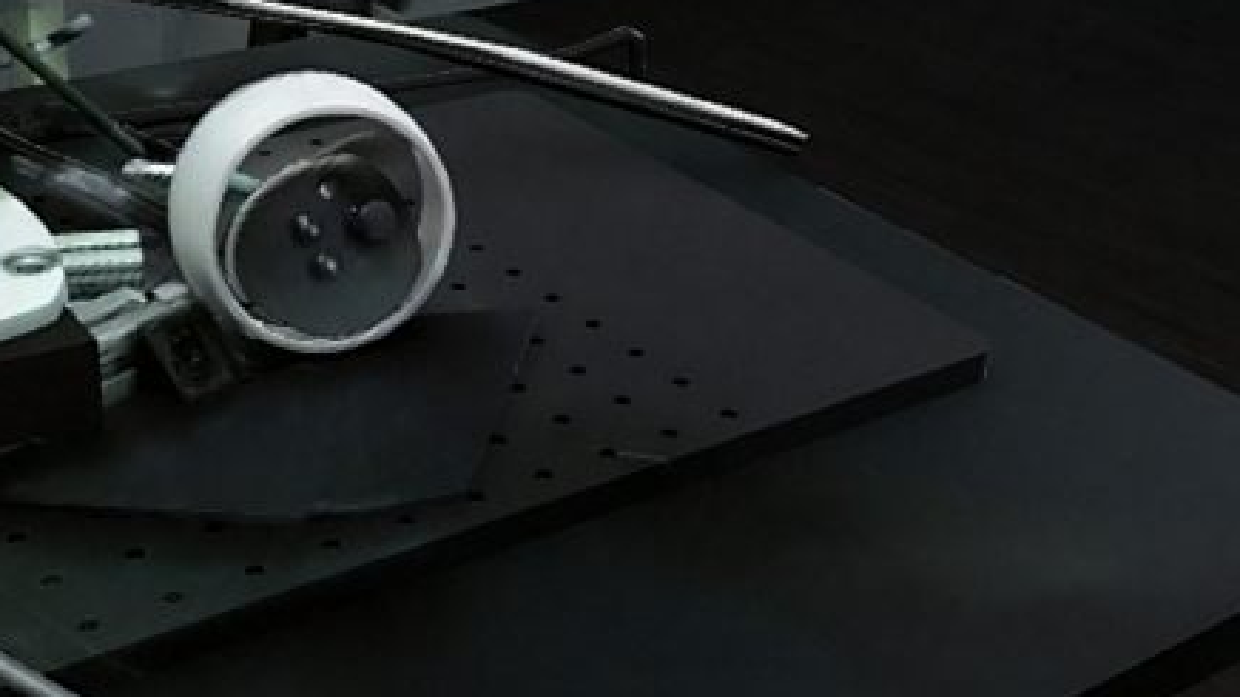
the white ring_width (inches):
4
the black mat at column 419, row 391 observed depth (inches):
25
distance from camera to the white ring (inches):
25
